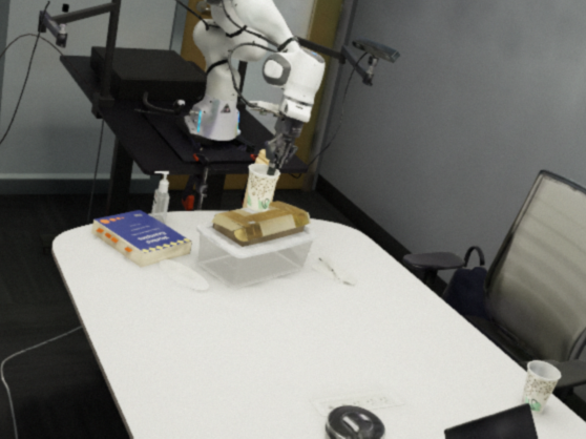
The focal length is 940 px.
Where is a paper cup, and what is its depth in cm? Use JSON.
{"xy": [264, 190], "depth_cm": 257.4}
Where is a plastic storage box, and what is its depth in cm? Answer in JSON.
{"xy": [208, 257], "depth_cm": 271.1}
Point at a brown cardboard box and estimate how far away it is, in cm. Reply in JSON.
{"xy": [239, 225], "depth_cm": 264.4}
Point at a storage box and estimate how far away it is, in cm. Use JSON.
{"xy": [227, 245], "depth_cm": 263.0}
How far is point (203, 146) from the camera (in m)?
3.228
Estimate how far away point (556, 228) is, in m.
3.114
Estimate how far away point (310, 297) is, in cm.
270.8
